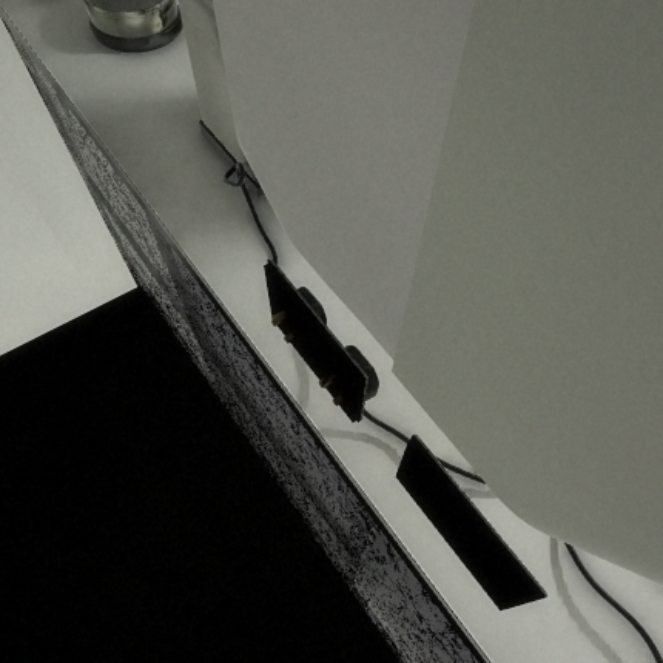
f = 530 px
Taking depth into account, the wall socket near (450, 511) and the black cable near (657, 657) are 34 cm apart.
The spot at (421, 99) and the black cable near (657, 657) differ in depth, and the closer of them is the spot at (421, 99).
Measured from the camera, the spot at (652, 660) is 51 cm away.
The distance between the lens and the wall socket near (450, 511) is 38 cm.
The spot at (487, 275) is at a depth of 24 cm.
The range from the camera to the spot at (364, 107) is 26 cm.
